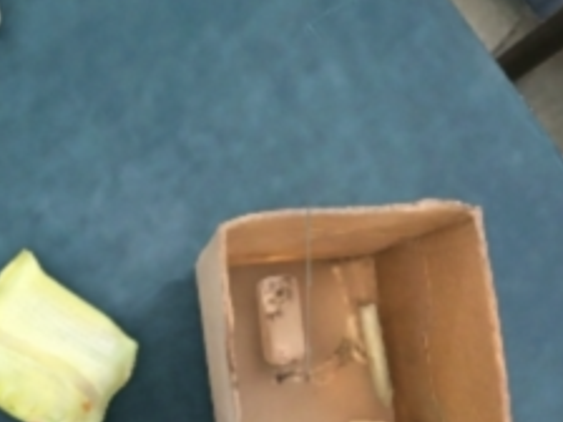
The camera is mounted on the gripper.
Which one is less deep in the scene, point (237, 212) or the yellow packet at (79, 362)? yellow packet at (79, 362)
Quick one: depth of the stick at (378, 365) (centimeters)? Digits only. 45.5
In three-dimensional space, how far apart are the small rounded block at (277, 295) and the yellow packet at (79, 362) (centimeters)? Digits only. 12.7
